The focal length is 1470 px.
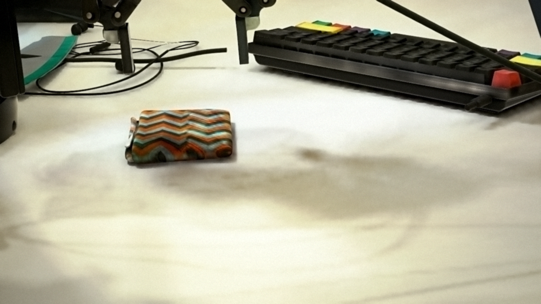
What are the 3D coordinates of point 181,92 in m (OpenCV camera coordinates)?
(-0.080, -0.054, 1.332)

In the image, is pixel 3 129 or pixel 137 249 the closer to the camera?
pixel 137 249

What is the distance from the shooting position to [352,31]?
1.384 meters

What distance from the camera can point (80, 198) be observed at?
1.095 meters

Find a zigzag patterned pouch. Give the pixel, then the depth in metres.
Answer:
(194, 133), 1.177 metres

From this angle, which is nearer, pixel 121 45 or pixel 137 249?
pixel 137 249

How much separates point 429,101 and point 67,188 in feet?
1.091

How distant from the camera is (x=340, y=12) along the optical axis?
61.97 inches

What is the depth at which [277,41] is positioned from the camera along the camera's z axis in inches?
53.44

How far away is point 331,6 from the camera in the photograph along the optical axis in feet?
5.247

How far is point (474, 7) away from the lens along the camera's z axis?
1.558 meters

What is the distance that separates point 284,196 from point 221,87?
0.286m

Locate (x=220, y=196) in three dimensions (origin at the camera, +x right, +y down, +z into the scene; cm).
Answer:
(-3.6, 3.3, 108.1)

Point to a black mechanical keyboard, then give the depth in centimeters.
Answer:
[465,72], 122.0 centimeters

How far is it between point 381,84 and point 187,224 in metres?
0.315

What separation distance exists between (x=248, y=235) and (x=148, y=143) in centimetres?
18.3

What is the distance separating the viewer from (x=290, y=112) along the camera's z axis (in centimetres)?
125.8

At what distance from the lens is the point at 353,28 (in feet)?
4.610

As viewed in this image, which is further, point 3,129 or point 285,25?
point 285,25

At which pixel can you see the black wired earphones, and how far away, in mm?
[61,94], 1342 mm
